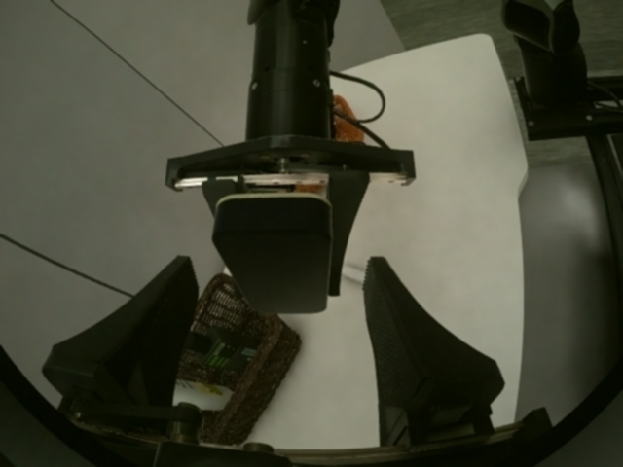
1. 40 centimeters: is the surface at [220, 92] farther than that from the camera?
Yes
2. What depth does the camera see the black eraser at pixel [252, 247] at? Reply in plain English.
Maybe 13.3 centimeters.
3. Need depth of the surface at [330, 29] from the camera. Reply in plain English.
Depth: 22.0 centimeters.
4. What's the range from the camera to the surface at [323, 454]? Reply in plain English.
7.0 centimeters, roughly.
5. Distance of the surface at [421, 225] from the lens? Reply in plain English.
I'd estimate 47.6 centimeters.
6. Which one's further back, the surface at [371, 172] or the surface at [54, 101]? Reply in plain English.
The surface at [54, 101] lies farther out.
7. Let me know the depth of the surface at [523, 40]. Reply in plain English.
Depth: 30.6 centimeters.
